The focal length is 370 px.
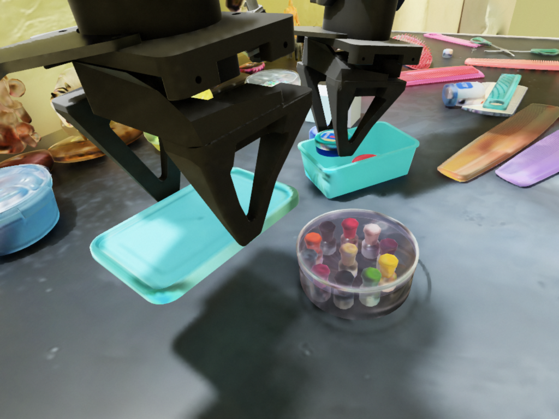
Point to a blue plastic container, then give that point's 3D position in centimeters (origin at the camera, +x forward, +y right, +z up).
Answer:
(33, 180), at (34.1, -22.9, 2.7)

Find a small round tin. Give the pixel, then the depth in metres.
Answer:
(327, 139), 0.347 metres

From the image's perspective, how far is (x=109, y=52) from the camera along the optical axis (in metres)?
0.12

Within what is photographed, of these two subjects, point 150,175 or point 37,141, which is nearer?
point 150,175

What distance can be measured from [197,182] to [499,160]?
35.6 centimetres

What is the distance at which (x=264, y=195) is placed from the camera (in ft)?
0.59

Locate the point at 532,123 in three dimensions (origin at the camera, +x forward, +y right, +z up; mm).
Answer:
(439, 304, 103)

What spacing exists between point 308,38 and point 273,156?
190mm

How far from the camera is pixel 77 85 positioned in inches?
17.69

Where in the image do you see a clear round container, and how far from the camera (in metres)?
(349, 306), 0.237 metres

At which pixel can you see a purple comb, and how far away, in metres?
(529, 173), 0.355 metres

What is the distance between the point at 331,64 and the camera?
29.0 centimetres

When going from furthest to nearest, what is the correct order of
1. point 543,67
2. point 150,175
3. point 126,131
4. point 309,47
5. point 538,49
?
point 538,49, point 543,67, point 126,131, point 309,47, point 150,175

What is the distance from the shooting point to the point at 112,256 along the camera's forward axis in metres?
0.19

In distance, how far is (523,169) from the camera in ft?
1.19

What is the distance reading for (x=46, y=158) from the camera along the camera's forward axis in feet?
1.47

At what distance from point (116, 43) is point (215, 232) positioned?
0.10m

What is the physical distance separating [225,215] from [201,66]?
0.07 meters

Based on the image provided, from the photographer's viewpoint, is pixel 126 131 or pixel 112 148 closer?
pixel 112 148

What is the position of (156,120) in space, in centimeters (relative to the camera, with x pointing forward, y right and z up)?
(12.8, -4.3, 3.1)

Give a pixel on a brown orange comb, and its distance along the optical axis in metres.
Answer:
[520, 124], 0.443 metres

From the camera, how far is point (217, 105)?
4.81 inches
